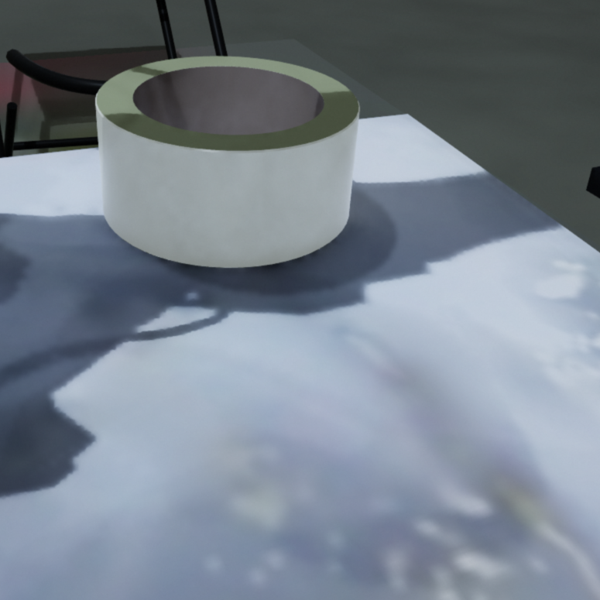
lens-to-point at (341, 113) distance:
314 mm
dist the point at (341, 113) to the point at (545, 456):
151 mm
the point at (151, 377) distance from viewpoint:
252 mm
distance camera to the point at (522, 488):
224 mm
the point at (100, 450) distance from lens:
226 mm
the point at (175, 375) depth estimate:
254 mm
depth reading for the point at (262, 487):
219 mm
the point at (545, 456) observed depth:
235 mm
